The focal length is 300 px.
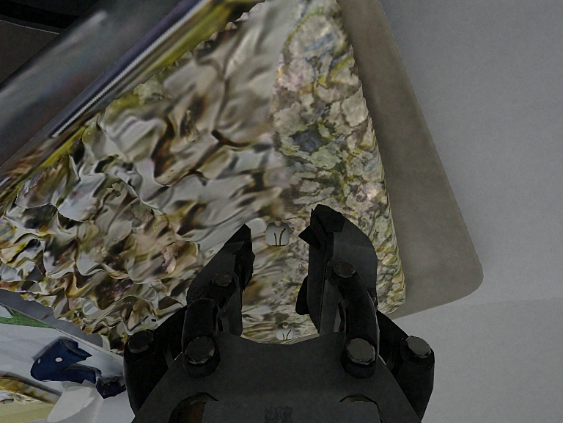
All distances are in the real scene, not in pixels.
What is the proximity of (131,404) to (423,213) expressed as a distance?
0.173m

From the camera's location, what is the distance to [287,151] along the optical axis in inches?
5.60

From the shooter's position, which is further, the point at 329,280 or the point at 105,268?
the point at 105,268

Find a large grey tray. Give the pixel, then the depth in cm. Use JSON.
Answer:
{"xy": [413, 195], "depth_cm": 17.7}

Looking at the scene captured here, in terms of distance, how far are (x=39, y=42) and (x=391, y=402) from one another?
42.07 inches

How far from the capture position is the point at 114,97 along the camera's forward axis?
131 millimetres

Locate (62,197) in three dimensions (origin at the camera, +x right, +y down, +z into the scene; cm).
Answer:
(-11.4, -0.7, 15.6)

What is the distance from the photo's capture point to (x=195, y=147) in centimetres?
13.8

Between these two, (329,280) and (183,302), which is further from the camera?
(183,302)

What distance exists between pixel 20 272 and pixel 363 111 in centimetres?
23.1

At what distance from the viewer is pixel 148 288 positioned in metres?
0.211

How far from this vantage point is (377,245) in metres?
0.191

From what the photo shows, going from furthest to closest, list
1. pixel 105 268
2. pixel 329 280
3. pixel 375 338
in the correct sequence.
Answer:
pixel 105 268 → pixel 329 280 → pixel 375 338

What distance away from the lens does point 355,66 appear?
0.128 metres

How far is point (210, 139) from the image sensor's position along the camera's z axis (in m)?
0.139

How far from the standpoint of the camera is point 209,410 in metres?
0.072

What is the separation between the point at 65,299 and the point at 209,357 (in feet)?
0.668

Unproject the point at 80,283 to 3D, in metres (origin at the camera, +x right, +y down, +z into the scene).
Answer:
(-0.128, 0.046, 0.191)
